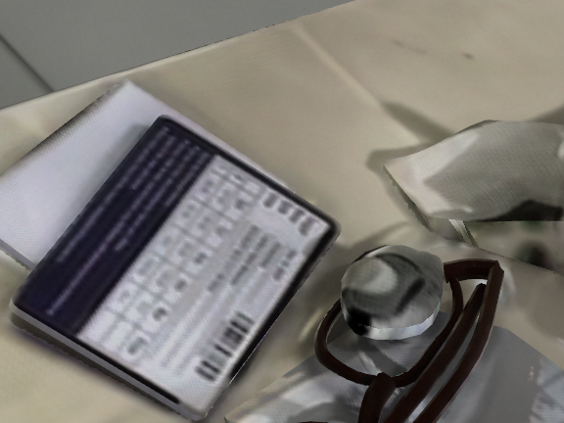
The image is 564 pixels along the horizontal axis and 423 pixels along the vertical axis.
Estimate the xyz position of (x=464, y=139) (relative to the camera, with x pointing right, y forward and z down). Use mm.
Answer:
(48, 728, -19)

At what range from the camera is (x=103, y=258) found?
2.132 feet

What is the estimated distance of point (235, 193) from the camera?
2.242 ft

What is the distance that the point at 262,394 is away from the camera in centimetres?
63.9

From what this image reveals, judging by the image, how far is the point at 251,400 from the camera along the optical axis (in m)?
0.636

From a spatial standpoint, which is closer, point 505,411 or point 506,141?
point 505,411

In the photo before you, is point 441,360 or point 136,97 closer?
point 441,360

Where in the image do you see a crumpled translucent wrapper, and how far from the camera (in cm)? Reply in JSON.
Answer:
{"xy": [560, 227], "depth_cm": 70.4}

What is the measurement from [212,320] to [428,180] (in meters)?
0.093

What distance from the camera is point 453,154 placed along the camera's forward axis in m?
0.724

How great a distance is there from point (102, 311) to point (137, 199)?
0.041m

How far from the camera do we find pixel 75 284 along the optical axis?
2.101 feet

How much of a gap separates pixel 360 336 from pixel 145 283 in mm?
55

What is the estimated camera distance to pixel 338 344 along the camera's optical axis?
66.0cm

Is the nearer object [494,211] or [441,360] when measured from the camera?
[441,360]

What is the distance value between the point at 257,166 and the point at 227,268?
0.043 meters

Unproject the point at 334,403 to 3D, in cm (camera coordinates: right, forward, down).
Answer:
(1.2, 64.5, 4.5)

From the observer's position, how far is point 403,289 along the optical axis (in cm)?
65.8

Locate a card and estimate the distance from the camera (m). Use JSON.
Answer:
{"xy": [141, 299], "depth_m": 0.645}
